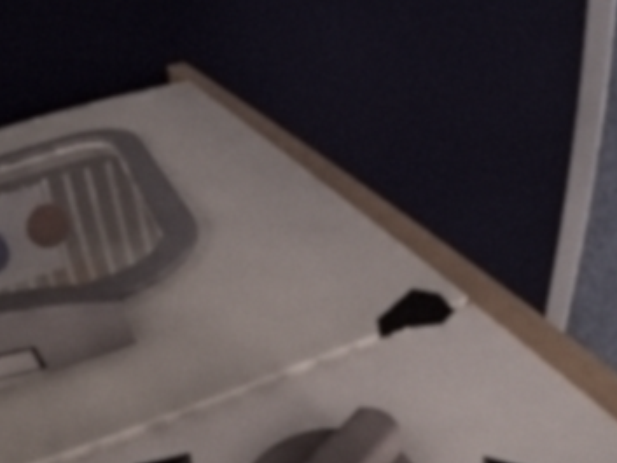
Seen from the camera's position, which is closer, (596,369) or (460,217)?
(596,369)

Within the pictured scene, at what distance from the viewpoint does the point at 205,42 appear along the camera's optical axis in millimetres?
526

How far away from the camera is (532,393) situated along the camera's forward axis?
0.145m

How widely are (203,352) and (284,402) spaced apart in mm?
30

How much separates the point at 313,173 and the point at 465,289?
10.8 centimetres

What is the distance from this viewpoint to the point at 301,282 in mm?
192

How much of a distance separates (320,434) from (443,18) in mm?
600

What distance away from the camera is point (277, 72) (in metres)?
0.572

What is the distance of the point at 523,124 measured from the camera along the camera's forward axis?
762mm

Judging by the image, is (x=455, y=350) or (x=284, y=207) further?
(x=284, y=207)

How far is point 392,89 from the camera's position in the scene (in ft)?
2.109

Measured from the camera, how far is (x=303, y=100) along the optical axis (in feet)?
1.967

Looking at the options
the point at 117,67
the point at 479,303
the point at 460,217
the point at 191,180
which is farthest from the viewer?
the point at 460,217

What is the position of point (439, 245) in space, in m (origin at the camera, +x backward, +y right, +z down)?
(-0.212, 0.048, 0.005)

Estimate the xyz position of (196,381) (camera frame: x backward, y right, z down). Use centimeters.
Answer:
(-15.4, -3.1, 4.0)

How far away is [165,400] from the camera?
148mm
